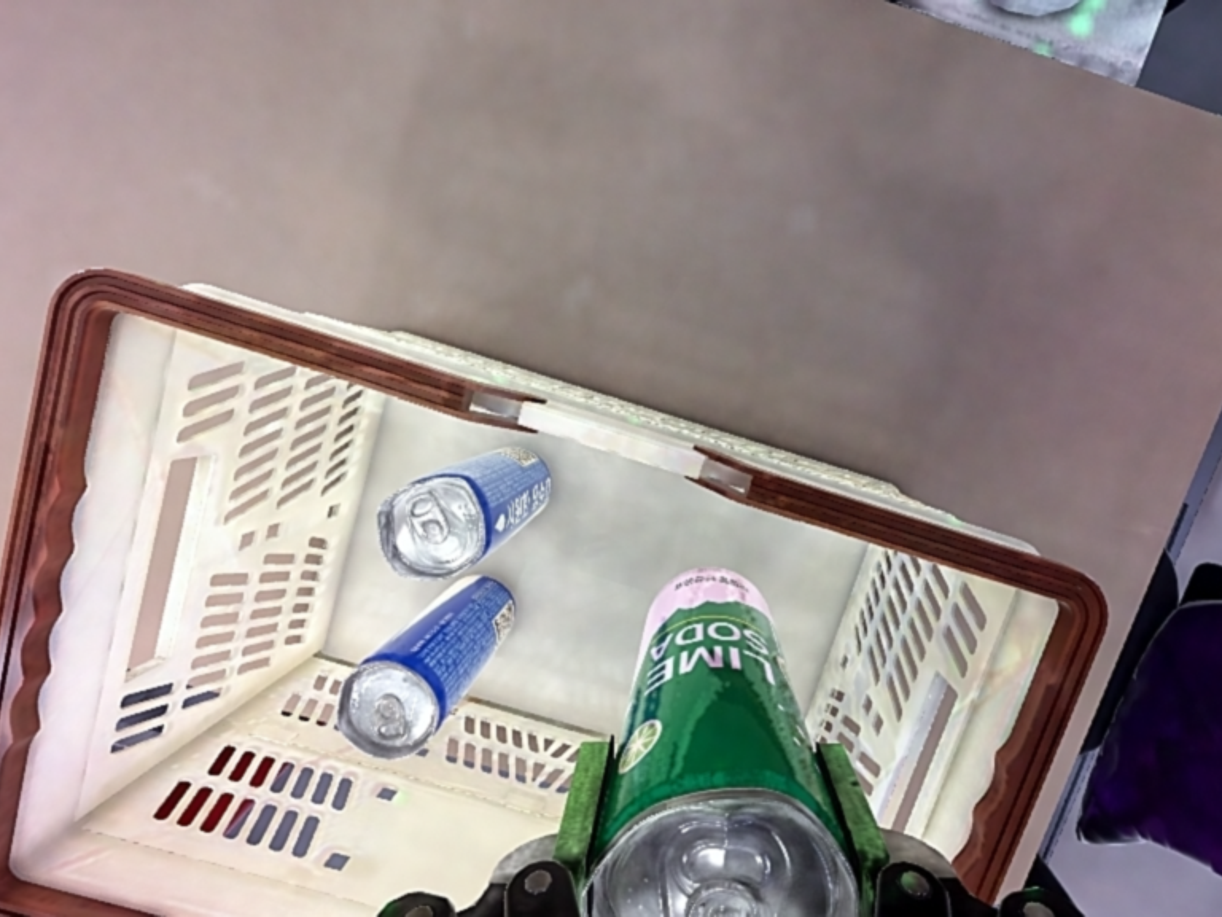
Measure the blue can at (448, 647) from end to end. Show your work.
True size ~ 12.9 cm
Endpoints: (351, 745), (507, 589)
Apparent size = sqrt((507 - 351)**2 + (745 - 589)**2) = 221 px
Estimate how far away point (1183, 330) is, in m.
0.398
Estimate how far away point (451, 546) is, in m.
0.271
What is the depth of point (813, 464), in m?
0.394
